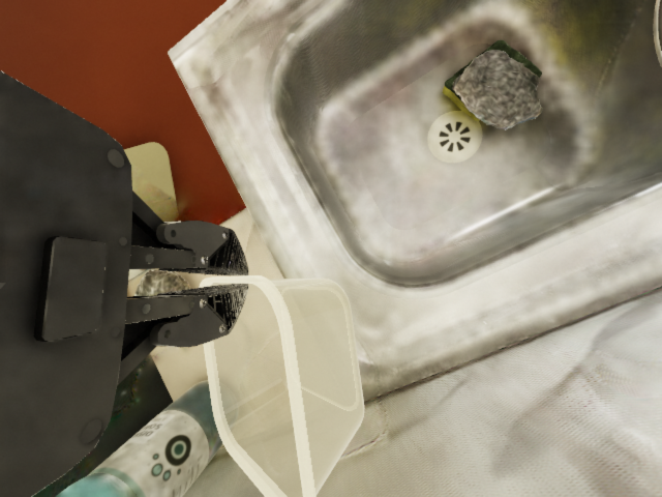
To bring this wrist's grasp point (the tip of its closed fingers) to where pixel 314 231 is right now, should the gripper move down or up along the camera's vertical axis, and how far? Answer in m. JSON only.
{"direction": "up", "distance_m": 0.045}

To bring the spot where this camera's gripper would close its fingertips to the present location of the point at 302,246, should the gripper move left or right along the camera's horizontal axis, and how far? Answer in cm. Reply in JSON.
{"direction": "right", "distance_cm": 3.5}

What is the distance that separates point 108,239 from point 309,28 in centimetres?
34.4

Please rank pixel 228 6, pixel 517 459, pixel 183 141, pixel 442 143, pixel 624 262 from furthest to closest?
pixel 183 141, pixel 442 143, pixel 228 6, pixel 624 262, pixel 517 459

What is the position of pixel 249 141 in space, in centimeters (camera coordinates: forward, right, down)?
(30.8, -10.1, -13.3)

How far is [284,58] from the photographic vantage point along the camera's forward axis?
29.8 cm

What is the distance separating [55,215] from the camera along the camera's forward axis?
52 mm

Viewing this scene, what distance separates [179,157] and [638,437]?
1.567m

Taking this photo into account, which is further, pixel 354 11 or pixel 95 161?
pixel 354 11

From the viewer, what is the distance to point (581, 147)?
0.354 metres

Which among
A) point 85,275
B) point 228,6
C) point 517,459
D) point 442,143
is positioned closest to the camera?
point 85,275

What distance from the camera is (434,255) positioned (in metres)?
0.381

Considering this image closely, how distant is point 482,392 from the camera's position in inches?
8.38

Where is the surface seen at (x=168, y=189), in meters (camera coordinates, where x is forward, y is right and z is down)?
(1.270, -0.837, -0.300)

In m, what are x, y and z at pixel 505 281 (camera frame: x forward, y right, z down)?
(0.261, 0.184, 0.034)

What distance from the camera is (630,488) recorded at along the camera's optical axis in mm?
117

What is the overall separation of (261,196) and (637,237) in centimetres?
38.7

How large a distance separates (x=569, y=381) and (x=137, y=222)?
0.288 m

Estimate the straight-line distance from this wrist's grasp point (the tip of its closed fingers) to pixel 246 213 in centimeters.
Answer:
15.0

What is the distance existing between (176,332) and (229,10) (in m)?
0.371

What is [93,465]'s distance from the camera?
0.849ft

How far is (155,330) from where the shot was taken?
0.315ft

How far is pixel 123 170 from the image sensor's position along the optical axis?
0.068 m

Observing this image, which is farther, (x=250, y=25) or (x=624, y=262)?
(x=250, y=25)

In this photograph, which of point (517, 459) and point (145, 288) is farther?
point (145, 288)

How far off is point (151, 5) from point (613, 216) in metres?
1.950

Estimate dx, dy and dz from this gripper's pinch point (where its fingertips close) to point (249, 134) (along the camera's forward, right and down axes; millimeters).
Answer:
(111, -31, -167)
